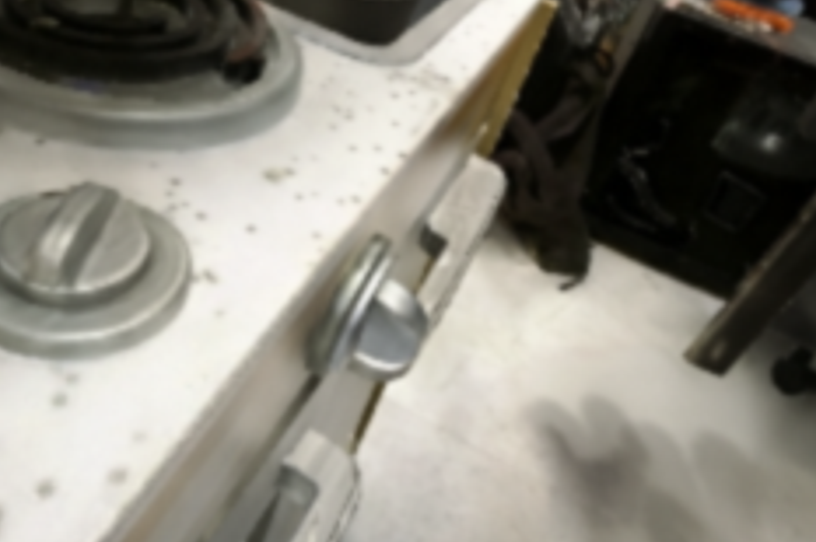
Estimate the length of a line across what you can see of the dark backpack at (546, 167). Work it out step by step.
True size ≈ 32.4 cm
Edges: (534, 262), (559, 66)
Size in pixels = √((559 − 534)² + (262 − 66)²) = 198 px
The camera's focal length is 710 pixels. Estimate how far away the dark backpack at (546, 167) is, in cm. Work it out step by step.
Depth = focal length × true size ÷ size in pixels = 710 × 32.4 ÷ 198 = 116.2 cm
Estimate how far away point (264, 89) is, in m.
0.242
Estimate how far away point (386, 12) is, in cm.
41.1
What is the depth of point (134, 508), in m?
0.132
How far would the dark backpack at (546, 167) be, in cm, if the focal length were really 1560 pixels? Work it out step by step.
Depth = focal length × true size ÷ size in pixels = 1560 × 32.4 ÷ 198 = 255.3 cm
